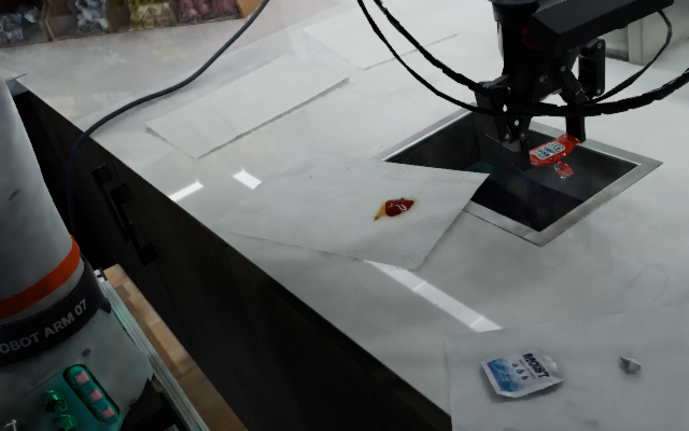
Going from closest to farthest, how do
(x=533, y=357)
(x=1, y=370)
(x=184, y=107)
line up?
(x=533, y=357) → (x=1, y=370) → (x=184, y=107)

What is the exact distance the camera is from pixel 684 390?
0.553 m

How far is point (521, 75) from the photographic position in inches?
28.17

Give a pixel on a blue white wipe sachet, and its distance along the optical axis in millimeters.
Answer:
[526,376], 588 millimeters

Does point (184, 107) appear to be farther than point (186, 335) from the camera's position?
No

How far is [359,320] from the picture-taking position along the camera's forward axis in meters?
0.699

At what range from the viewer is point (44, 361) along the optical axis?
0.665 metres

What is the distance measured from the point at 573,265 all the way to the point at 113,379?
439mm

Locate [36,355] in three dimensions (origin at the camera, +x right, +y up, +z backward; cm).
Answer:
(-26.7, -12.1, -65.8)

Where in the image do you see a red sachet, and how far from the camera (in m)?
[554,151], 0.777 m

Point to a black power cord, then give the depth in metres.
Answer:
[210,63], 1.326 metres

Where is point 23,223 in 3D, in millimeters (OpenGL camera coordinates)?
(-260, -7, -615)

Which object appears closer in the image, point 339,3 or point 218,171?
point 218,171

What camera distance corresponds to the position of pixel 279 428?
117.2 cm

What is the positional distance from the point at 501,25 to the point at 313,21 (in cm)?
81.6

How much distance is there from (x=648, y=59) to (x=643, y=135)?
0.641 feet

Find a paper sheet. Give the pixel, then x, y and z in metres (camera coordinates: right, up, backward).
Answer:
(374, 197), at (0.034, 0.020, -0.871)

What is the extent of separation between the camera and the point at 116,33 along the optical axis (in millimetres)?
1691

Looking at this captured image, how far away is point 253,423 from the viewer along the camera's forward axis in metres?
1.333

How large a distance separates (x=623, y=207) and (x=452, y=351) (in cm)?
25.3

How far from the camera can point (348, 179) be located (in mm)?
916
